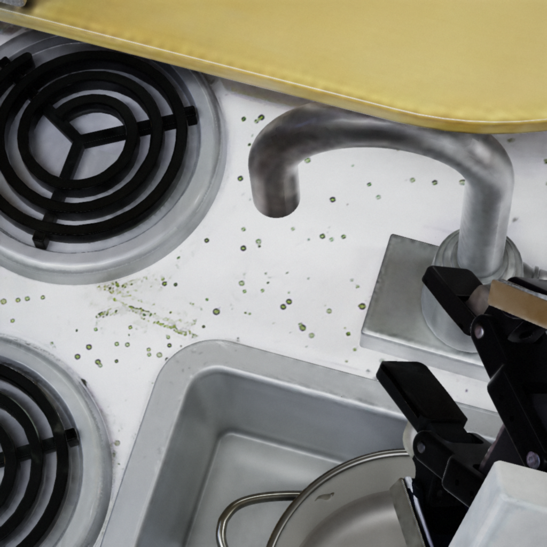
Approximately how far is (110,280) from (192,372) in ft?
0.20

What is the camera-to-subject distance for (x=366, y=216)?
0.90 meters

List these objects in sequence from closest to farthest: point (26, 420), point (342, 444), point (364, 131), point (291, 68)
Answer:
point (291, 68) → point (364, 131) → point (26, 420) → point (342, 444)

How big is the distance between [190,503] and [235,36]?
317mm

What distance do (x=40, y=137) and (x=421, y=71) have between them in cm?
30.9

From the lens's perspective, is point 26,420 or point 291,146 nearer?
point 291,146

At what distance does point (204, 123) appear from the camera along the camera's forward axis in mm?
913

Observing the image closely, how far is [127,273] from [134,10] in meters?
0.24

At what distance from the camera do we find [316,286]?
893 millimetres

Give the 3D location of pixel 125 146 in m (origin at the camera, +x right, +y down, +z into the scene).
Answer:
(-0.069, -0.059, 0.904)

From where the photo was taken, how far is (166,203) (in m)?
0.91

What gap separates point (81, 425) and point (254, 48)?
25.8 centimetres

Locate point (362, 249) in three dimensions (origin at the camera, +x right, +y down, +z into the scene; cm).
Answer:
(4.1, -1.1, 89.8)

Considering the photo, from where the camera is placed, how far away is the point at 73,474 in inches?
33.84

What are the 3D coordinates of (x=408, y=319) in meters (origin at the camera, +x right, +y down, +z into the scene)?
(0.060, 0.020, 0.867)

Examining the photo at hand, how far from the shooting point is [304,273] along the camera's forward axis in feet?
2.94

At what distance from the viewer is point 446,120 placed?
2.132 ft

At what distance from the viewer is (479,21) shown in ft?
2.17

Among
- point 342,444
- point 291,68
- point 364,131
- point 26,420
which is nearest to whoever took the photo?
point 291,68

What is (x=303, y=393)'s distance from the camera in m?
0.88

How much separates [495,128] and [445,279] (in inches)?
3.46

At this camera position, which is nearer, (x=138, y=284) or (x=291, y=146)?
(x=291, y=146)

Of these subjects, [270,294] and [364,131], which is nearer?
[364,131]
